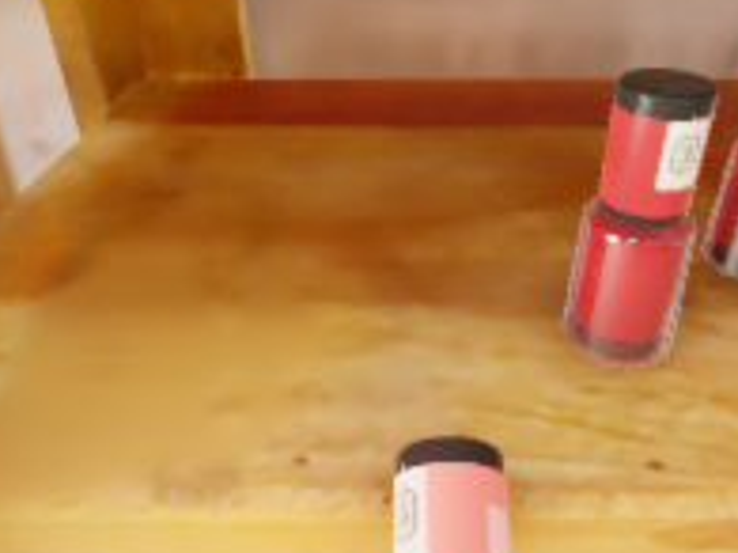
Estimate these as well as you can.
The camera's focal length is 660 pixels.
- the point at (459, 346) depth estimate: 18.5 centimetres
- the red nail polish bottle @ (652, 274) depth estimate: 15.6 centimetres
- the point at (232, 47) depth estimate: 39.9 centimetres
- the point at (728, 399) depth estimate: 16.3 centimetres
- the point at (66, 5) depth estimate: 32.1 centimetres
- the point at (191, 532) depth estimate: 14.5 centimetres
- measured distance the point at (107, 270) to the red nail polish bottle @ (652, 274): 16.7 centimetres
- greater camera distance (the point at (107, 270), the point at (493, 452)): The point at (107, 270)
